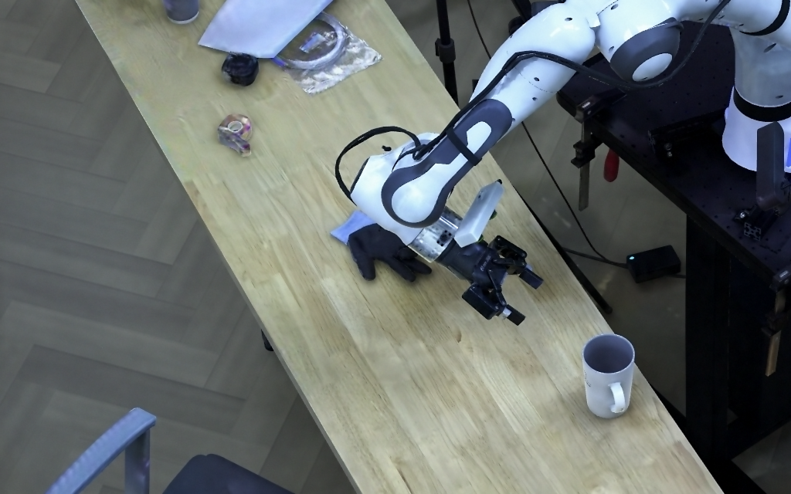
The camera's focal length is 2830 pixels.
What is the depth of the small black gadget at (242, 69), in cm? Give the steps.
True size ≈ 6.6 cm
Endpoints: (222, 65), (257, 72)
Apparent size = √((257 - 222)² + (72 - 65)²) = 36 px
Depth = focal length · true size / apparent size = 2830 · 6.6 / 36 = 518.8 cm
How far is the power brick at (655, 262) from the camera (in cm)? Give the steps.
True size ≈ 10.3 cm
Endpoints: (628, 270), (678, 257)
Apparent size = √((678 - 628)² + (270 - 257)²) = 52 px
Depth = focal length · true size / apparent size = 2830 · 10.3 / 52 = 560.6 cm
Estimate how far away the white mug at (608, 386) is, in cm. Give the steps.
True size ≈ 14.4 cm
Endpoints: (608, 333), (608, 418)
Apparent size = 418 - 333 = 85 px
Depth = focal length · true size / apparent size = 2830 · 14.4 / 85 = 479.4 cm
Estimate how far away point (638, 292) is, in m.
5.659
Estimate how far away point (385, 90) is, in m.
5.122
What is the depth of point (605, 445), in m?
4.571
